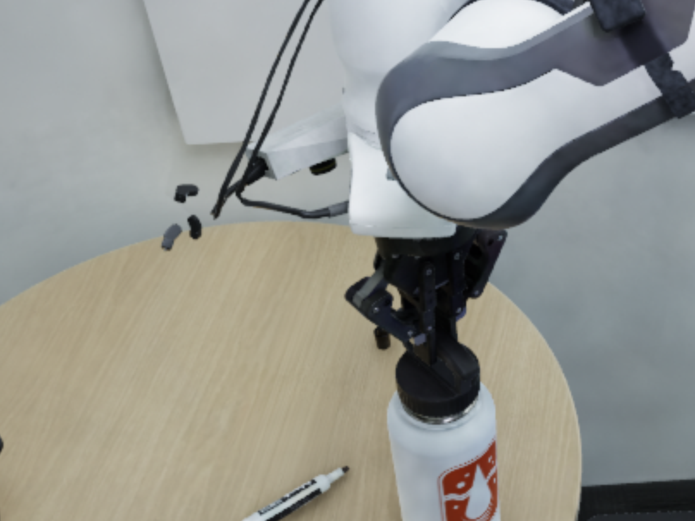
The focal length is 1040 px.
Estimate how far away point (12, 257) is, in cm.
141.2
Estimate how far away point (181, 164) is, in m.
1.33
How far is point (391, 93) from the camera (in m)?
0.51
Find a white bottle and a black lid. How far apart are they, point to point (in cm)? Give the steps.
White bottle: at (458, 446), depth ≈ 83.5 cm
Black lid: at (437, 394), depth ≈ 81.2 cm
Offset in the image plane ≈ 4.6 cm
Depth offset = 83.5 - 81.2 = 2.3 cm
Straight-line distance = √(offset in the image plane² + depth offset²) = √(4.6² + 2.3²) = 5.1 cm
